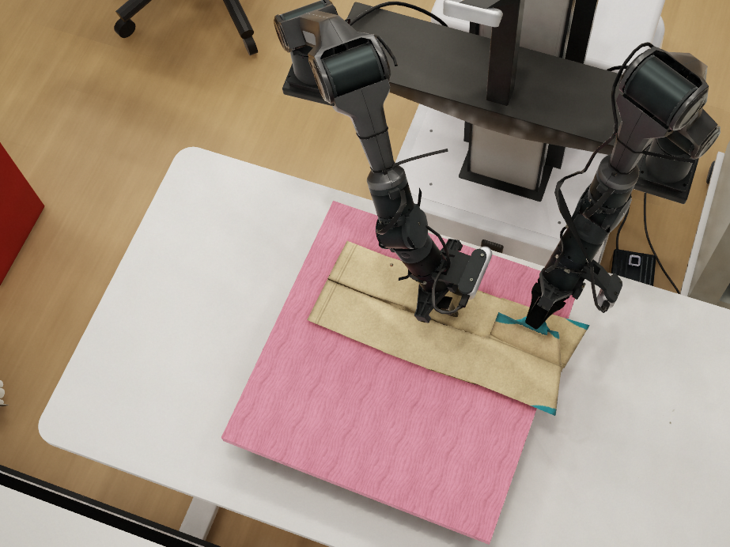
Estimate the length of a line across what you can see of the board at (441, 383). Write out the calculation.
Physical size ~ 44.7 cm
Edge pixels: (276, 319), (533, 419)
Apparent size = sqrt((533 - 276)**2 + (419 - 319)**2) = 276 px
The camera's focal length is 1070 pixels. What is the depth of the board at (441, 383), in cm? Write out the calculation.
Distance from the camera = focal length * physical size / apparent size = 1070 * 44.7 / 276 = 173.3 cm
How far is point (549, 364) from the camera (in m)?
1.706
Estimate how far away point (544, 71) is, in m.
1.868
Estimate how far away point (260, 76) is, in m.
2.966
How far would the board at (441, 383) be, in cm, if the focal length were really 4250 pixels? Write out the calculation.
Distance from the camera = focal length * physical size / apparent size = 4250 * 44.7 / 276 = 688.3 cm
